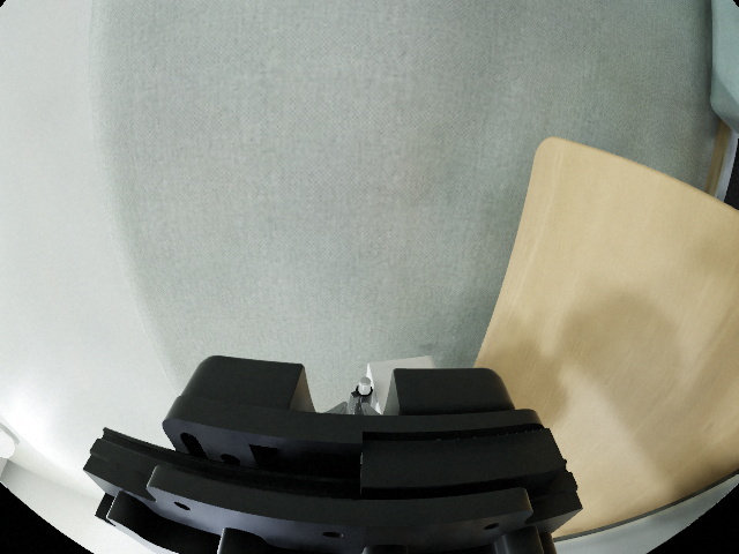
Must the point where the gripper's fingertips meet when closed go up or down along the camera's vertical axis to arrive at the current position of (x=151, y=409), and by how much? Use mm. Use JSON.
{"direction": "down", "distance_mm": 170}

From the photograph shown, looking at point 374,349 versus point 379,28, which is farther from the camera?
point 374,349

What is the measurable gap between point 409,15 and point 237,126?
14.9cm

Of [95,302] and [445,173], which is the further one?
[95,302]

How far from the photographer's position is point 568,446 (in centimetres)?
11.7

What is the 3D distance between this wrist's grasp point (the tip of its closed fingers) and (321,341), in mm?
164

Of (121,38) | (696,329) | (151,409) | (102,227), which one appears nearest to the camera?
(696,329)

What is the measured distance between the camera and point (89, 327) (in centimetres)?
33.5

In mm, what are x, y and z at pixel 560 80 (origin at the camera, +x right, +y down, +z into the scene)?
(164, -169, 198)

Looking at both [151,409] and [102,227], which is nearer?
[102,227]

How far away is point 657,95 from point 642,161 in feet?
0.271

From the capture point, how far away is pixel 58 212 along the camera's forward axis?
0.811 feet

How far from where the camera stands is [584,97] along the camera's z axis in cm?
20.6

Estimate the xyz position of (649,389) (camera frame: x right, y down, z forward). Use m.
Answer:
(0.103, 0.042, 0.078)

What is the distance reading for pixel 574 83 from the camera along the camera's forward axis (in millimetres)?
199

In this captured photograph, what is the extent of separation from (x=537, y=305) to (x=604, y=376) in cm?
5.6

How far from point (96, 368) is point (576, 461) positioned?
0.627 m

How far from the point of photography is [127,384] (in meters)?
0.402

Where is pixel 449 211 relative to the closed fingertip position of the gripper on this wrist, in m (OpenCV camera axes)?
(0.076, -0.123, 0.100)

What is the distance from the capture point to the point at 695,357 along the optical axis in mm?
60

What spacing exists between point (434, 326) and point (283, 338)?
15.6 cm

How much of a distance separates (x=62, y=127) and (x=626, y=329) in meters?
0.490

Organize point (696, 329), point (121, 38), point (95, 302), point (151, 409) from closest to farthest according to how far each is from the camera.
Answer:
point (696, 329) < point (121, 38) < point (95, 302) < point (151, 409)

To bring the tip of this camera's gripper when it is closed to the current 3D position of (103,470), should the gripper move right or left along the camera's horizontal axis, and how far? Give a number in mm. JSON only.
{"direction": "left", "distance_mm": 34}

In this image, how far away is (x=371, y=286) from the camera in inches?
11.24

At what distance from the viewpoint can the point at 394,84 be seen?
19.7 cm

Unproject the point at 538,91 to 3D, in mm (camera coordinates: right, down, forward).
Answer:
(140, -154, 204)
